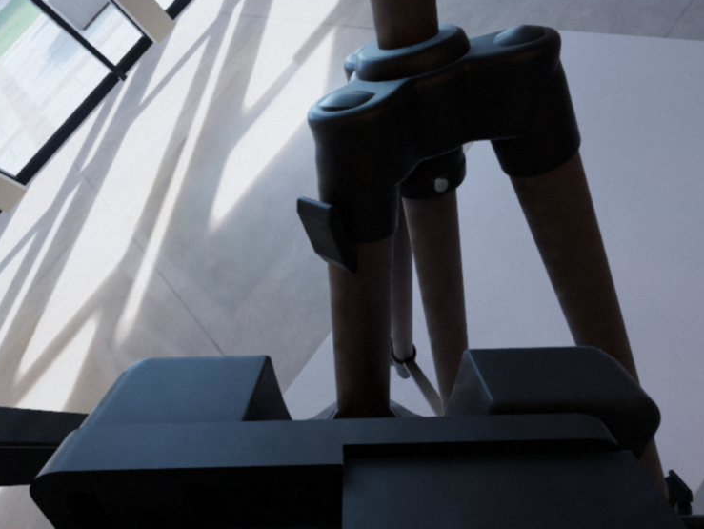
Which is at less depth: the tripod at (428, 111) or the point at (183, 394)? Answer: the point at (183, 394)
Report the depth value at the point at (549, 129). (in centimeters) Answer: about 8.9 cm
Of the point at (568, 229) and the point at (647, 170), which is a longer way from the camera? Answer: the point at (647, 170)
